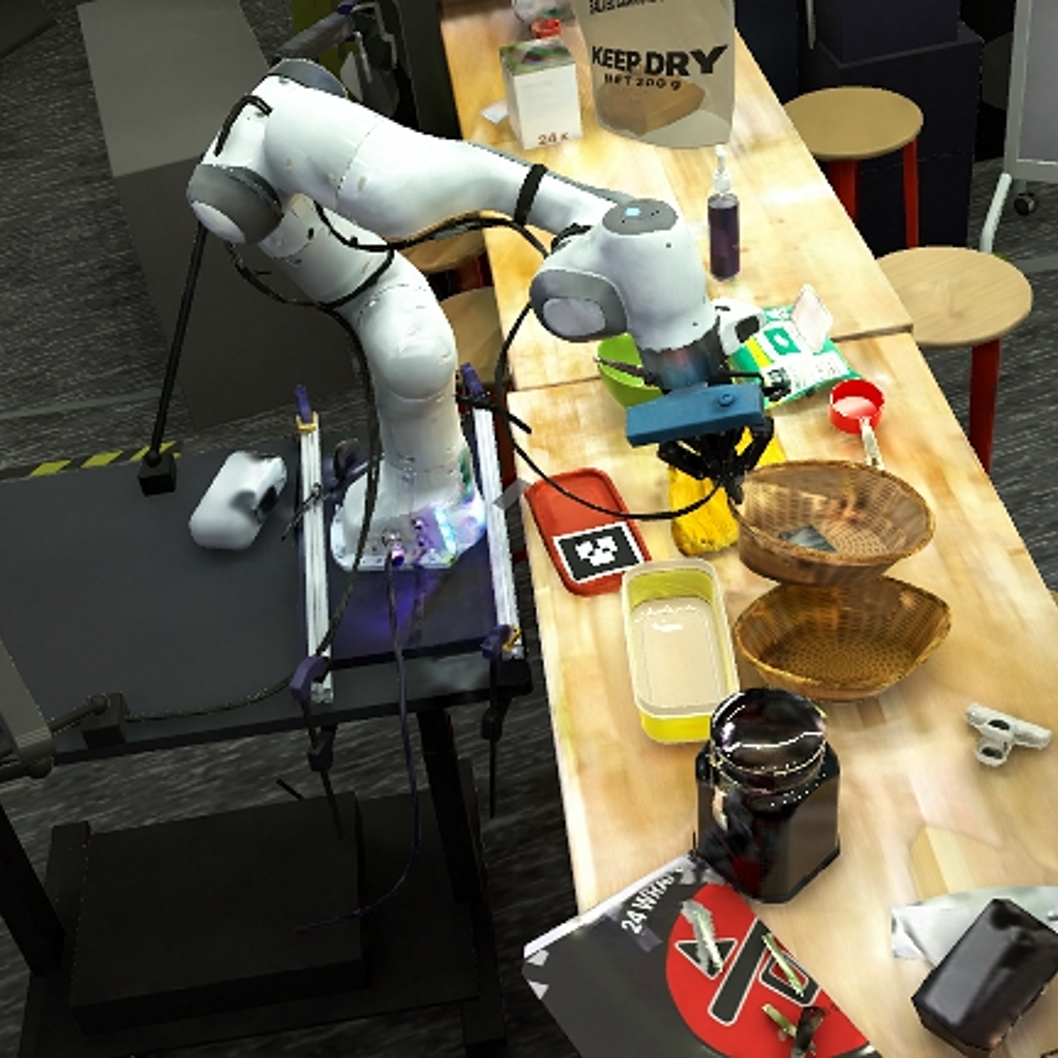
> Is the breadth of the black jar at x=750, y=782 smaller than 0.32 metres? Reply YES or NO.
YES
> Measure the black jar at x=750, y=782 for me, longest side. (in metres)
0.22
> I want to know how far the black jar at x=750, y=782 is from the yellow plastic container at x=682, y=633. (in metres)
0.40
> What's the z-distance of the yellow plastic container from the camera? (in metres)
1.76
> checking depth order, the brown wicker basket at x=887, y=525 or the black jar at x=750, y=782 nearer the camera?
black jar
